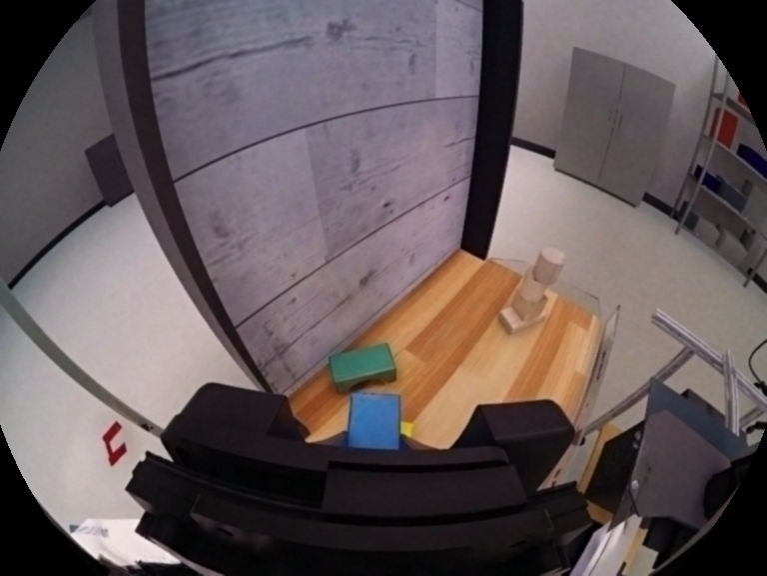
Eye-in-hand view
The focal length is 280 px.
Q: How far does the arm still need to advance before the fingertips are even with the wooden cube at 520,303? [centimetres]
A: Looks like 16 centimetres.
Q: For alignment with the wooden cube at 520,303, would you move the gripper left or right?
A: Pretty sure it's right.
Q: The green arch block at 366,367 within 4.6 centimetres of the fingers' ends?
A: no
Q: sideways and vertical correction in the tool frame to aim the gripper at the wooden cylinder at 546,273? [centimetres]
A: You'd move 17 centimetres right and 6 centimetres up.
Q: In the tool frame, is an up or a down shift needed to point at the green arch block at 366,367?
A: Move down.
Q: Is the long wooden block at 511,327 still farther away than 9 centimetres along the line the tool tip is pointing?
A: yes
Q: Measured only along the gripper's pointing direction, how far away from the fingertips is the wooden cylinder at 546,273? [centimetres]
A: About 13 centimetres, forward only.
